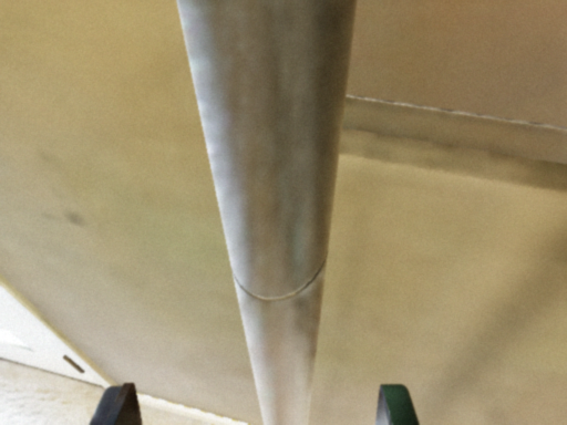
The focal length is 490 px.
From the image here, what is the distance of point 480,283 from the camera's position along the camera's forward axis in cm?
42.5

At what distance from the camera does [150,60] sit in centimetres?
31.2

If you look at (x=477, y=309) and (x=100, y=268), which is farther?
(x=100, y=268)

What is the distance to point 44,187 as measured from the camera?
19.24 inches

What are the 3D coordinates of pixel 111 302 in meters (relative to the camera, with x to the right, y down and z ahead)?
(-0.254, 0.133, 0.728)

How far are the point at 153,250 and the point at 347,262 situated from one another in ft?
0.72

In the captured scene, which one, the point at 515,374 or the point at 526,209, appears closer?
the point at 526,209

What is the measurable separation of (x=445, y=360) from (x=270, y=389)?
0.51 metres

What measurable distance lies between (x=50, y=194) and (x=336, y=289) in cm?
30.4

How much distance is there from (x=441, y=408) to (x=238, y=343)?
0.32m

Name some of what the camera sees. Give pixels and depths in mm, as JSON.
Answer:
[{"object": "floor lamp", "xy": [267, 180], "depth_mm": 57}]

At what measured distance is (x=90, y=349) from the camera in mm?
1009

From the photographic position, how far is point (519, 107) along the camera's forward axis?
24.6cm

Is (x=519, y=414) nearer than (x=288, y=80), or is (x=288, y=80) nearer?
(x=288, y=80)

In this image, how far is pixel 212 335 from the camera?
732 millimetres

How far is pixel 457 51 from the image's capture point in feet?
0.75

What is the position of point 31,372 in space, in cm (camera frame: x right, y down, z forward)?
(-70.7, 44.9, 138.7)

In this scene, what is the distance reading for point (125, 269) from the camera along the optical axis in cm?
60.8
